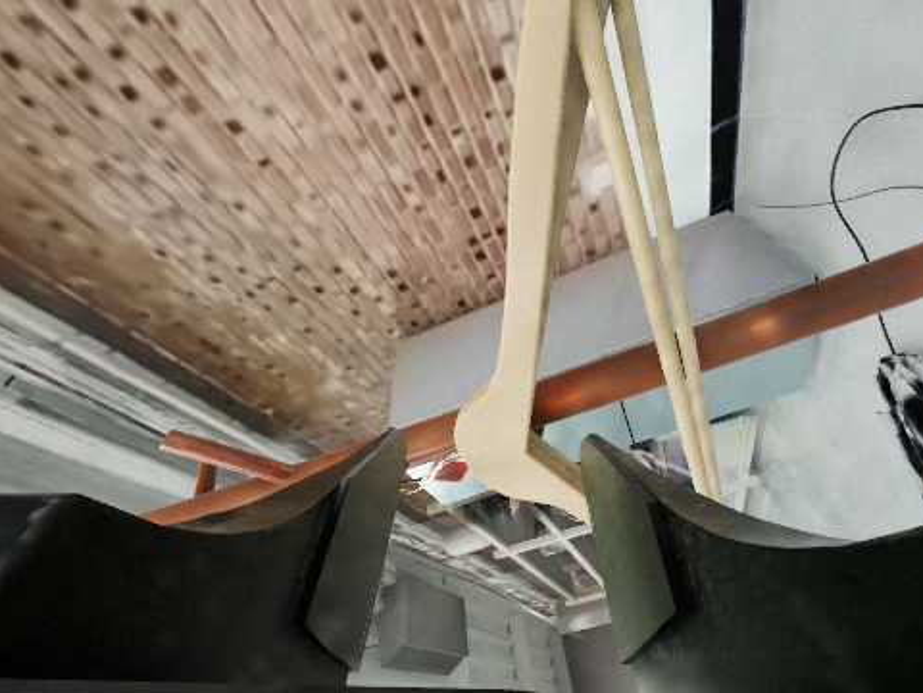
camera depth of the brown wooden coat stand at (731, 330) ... 0.26 meters
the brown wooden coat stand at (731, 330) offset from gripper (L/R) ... right by 0.15 meters
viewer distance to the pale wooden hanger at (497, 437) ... 0.25 meters
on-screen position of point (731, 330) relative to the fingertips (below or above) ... above
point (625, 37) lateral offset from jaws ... right by 0.05 meters
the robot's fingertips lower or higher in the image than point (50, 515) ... higher
